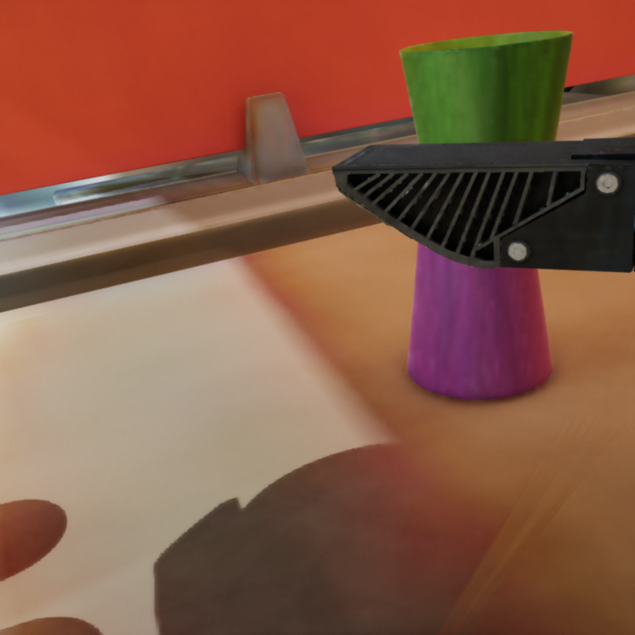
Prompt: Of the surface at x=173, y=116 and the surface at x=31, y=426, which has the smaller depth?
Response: surface at x=31, y=426

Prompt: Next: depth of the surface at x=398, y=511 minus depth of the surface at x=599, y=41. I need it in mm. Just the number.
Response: -480

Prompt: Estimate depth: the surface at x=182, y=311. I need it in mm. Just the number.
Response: 522

